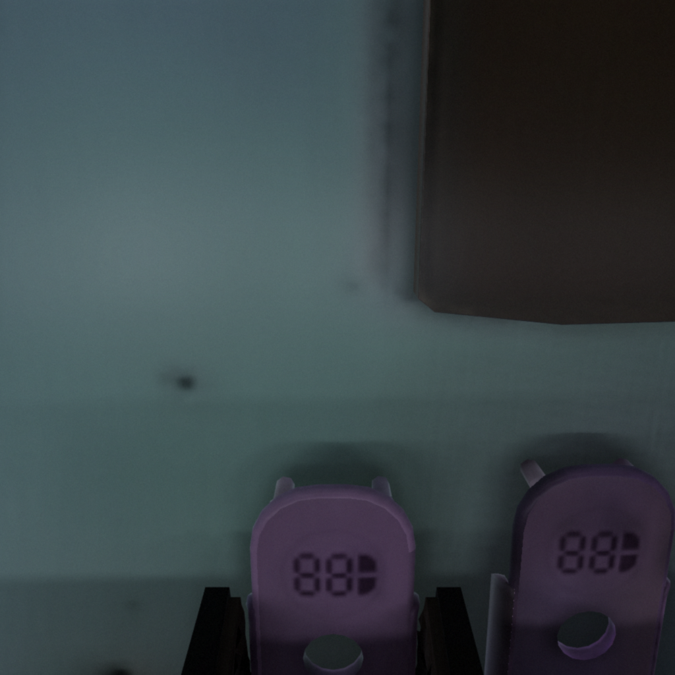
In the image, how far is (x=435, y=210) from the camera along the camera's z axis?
0.321ft

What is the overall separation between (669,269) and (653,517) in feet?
0.14

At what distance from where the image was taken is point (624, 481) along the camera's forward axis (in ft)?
0.34

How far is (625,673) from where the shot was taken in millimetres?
115

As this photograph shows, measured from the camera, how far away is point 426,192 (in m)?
0.10

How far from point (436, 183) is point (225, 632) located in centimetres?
7.9

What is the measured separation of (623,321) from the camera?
0.338ft

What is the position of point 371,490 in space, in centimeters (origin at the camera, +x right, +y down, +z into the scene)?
(0.6, 2.5, 10.3)

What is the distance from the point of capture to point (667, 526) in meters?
0.11

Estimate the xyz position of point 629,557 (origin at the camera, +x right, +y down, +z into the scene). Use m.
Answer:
(0.051, 0.038, 0.108)

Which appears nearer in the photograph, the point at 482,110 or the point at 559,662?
the point at 482,110

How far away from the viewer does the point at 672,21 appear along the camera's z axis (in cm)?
9.1

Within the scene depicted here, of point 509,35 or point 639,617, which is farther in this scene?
point 639,617

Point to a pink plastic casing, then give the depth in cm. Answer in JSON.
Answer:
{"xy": [304, 595], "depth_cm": 10.6}

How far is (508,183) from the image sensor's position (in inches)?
3.81

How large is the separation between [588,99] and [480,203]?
22mm
